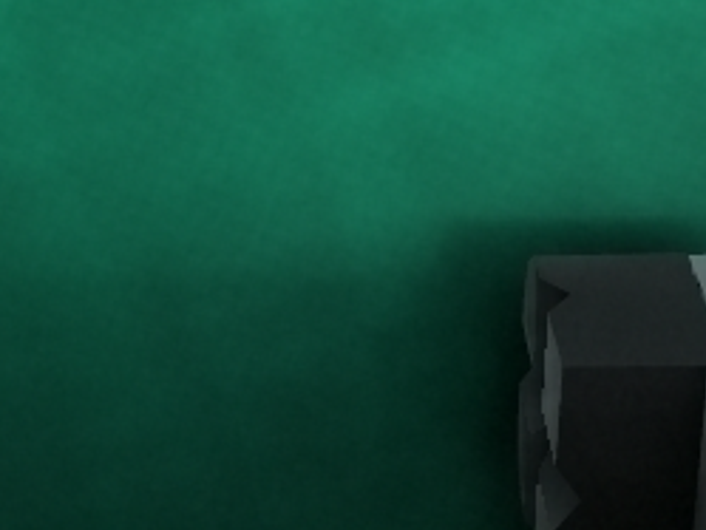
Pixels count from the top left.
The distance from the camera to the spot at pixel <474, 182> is 15cm.
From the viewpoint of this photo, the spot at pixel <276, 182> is 15cm away.
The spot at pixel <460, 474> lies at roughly 14cm from the camera.
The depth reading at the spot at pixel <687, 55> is 15cm.
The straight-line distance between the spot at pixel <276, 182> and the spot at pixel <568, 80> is 2cm.
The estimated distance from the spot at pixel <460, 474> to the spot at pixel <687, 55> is 3cm.
